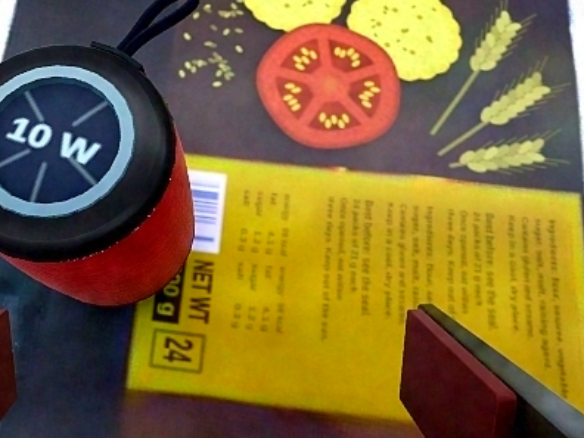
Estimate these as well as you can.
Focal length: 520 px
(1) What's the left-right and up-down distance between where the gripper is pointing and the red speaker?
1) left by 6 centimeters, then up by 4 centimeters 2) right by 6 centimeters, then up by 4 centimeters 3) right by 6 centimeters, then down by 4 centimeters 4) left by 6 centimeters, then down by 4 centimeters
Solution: 1
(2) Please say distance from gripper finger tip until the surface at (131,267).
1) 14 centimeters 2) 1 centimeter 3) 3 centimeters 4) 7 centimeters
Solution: 4
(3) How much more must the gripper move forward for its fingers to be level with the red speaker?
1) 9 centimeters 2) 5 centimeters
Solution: 2
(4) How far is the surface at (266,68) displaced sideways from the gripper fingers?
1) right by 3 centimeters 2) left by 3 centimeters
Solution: 1
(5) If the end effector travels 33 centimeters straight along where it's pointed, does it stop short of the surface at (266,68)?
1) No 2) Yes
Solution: 1
